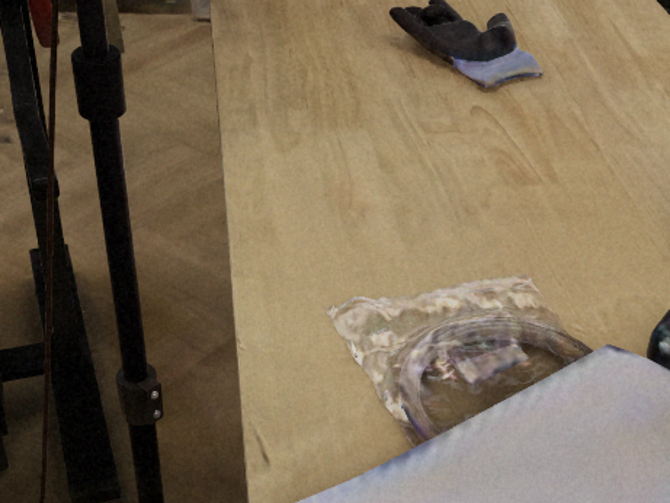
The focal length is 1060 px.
what is distance of point (650, 93) to the camera
[centimetres] 106.3 cm
what is distance of point (586, 358) to the camera
[centimetres] 71.8 cm
what is distance of the black glove located at (487, 66) to the camera
[centimetres] 108.8 cm
what is distance of point (422, 256) to the camera
[centimetres] 83.9 cm
what is distance of the clear plastic bag located at (457, 333) to the camera
[centimetres] 73.8 cm
